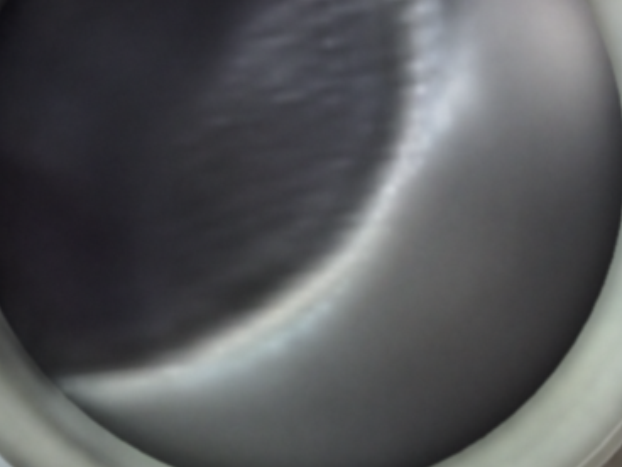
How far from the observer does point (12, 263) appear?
3.62 inches

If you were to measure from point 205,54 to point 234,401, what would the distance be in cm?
2.8

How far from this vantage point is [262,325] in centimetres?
9.3

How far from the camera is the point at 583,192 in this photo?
0.095 m

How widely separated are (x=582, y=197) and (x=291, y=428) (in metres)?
0.030

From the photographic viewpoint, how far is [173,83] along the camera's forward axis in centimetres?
9.3

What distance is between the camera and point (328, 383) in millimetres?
93

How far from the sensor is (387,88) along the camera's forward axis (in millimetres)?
94

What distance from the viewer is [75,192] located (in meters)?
0.092

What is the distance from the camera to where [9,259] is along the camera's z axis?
3.62 inches

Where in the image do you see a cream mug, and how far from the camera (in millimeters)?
(316, 261), 93 millimeters

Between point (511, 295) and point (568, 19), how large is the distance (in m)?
0.023

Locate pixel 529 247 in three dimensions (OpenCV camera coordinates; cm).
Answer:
(1.8, 0.1, 9.5)

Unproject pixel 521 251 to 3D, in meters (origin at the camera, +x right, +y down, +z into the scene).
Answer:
(0.017, 0.001, 0.095)
